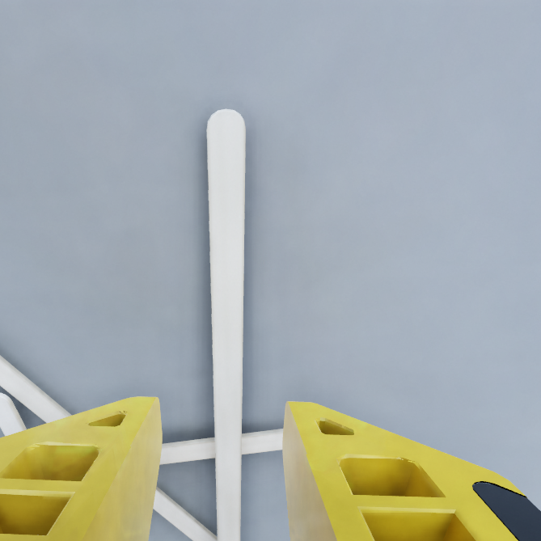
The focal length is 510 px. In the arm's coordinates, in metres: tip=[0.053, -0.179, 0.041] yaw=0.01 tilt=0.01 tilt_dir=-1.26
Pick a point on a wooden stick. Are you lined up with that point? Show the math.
Wooden stick: pixel (226, 124)
Going straight down, the gripper lands at: (221, 365)
Offset right in the picture ≈ 0.001 m
Offset up in the picture ≈ 0.051 m
Picture right, in the arm's axes = (cos(yaw), sin(yaw)) = (cos(0.01), sin(0.01)) = (1.000, 0.010)
Picture up, in the arm's axes = (-sin(yaw), cos(yaw)) = (-0.010, 1.000)
Move = offset right * picture right + offset up * picture up = 0.001 * (1.000, 0.010) + 0.051 * (-0.010, 1.000) = (0.000, 0.051) m
New position = tip + move = (0.053, -0.179) + (0.000, 0.051) = (0.053, -0.128) m
Length of the move = sqrt(0.000^2 + 0.051^2) = 0.051 m
Lined up (within 0.02 m)? 0.051 >= 0.02, so no
